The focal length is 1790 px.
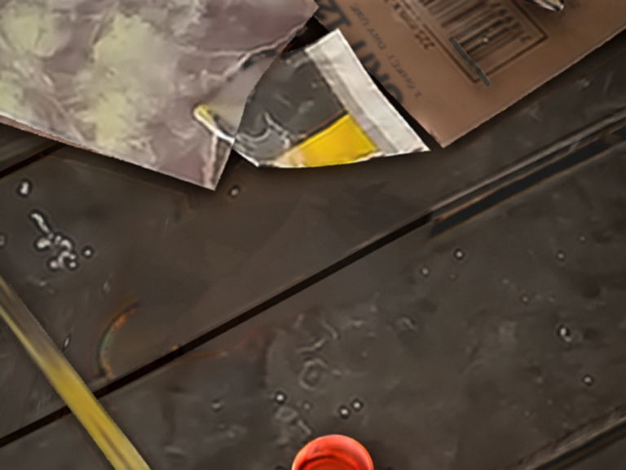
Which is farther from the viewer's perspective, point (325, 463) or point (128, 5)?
point (128, 5)

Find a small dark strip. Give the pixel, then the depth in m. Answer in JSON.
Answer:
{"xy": [469, 60], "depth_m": 0.746}

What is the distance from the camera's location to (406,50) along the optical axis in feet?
2.469

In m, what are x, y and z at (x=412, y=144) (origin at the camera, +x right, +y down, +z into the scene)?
(0.040, -0.037, 0.729)

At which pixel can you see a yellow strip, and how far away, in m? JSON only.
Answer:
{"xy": [44, 359], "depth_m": 0.692}

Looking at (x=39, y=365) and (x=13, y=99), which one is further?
(x=13, y=99)

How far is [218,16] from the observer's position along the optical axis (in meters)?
0.751

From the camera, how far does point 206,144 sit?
730mm

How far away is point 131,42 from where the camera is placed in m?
0.745

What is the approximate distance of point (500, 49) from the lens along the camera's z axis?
2.476 feet

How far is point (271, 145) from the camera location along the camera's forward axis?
0.732m

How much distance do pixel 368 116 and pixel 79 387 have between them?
163mm

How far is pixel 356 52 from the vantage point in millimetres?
751

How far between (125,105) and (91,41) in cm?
3.3

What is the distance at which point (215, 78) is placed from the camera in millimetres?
740

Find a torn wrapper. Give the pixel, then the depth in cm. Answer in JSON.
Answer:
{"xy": [332, 123], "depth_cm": 73.6}

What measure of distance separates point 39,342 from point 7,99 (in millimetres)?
107

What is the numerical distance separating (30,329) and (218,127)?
0.372ft

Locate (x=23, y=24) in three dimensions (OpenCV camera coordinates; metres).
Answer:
(-0.121, -0.088, 0.745)

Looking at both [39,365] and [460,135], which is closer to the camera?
[39,365]
